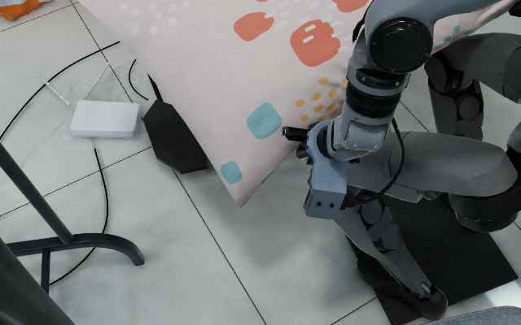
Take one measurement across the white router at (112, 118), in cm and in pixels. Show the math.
True size ≈ 16.8 cm
Edges: (72, 117), (139, 120)
Size in the image = √((139 − 72)² + (120 − 117)²) = 67 px
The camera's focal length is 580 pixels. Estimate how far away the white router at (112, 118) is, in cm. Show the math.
Distance from the camera = focal length × true size ÷ size in the image = 580 × 16.8 ÷ 67 = 145.4 cm
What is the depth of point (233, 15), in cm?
88.3
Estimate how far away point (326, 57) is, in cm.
87.4
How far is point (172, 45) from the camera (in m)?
0.888
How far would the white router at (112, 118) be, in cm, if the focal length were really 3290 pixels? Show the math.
Distance from the camera = focal length × true size ÷ size in the image = 3290 × 16.8 ÷ 67 = 825.0 cm
